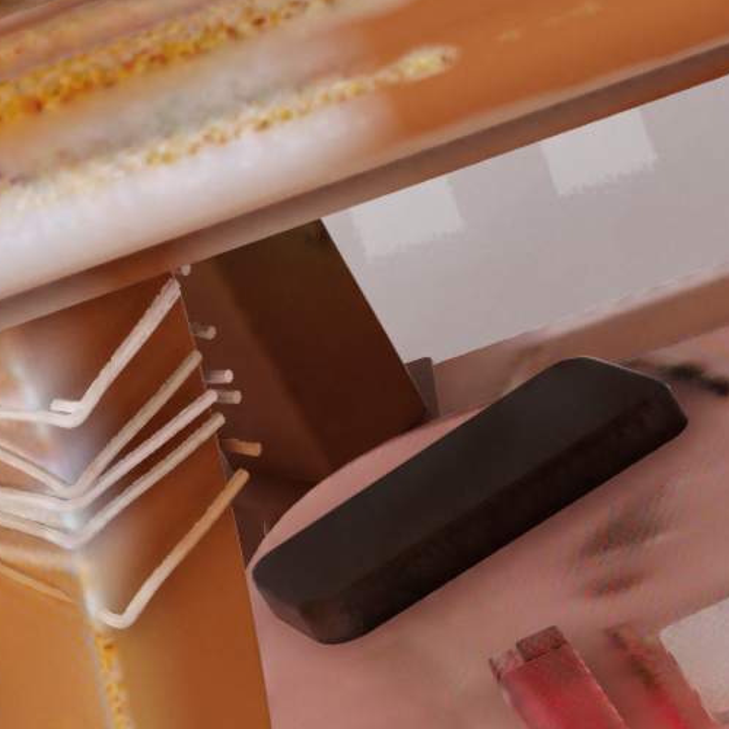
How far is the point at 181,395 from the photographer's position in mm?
1194

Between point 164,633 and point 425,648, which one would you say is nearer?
point 164,633

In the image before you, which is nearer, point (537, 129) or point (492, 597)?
point (537, 129)

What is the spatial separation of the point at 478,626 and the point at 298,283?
30.7 centimetres

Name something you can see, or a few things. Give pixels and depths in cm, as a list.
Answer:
- red lighter (560, 704): 137.2 cm
- black rectangular block (379, 541): 147.4 cm

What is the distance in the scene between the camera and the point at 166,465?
3.893 feet

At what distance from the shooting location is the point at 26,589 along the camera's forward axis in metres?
1.197

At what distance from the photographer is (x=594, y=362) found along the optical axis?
1.523 m

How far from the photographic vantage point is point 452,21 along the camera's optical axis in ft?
3.649

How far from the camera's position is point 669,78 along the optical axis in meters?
1.142

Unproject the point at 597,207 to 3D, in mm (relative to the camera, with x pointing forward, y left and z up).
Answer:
(2015, -84, 57)

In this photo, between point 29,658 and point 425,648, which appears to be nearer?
point 29,658

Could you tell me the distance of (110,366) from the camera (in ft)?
3.827

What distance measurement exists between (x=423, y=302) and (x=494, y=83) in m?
0.884

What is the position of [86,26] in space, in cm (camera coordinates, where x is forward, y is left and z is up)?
(111.7, 5.6, 6.8)

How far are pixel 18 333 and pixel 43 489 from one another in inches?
1.60

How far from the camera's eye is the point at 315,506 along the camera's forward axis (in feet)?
5.028

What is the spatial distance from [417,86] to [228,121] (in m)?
0.039
